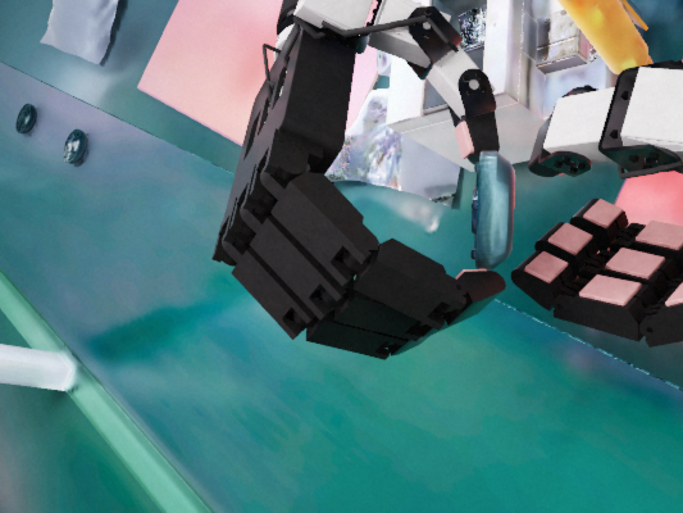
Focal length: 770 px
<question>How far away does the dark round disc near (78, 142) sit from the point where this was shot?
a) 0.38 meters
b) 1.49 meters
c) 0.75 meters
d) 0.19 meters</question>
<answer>b) 1.49 meters</answer>
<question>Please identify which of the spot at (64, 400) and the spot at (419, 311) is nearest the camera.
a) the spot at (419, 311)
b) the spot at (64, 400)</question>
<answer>a) the spot at (419, 311)</answer>
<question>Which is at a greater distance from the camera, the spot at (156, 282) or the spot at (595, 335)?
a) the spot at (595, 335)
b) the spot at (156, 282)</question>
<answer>b) the spot at (156, 282)</answer>
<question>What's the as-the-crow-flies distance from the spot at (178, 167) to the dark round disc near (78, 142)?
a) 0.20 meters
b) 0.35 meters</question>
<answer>b) 0.35 meters</answer>
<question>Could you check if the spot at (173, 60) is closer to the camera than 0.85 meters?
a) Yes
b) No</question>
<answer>b) No</answer>
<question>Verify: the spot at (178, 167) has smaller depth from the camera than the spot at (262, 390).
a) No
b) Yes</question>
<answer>a) No</answer>
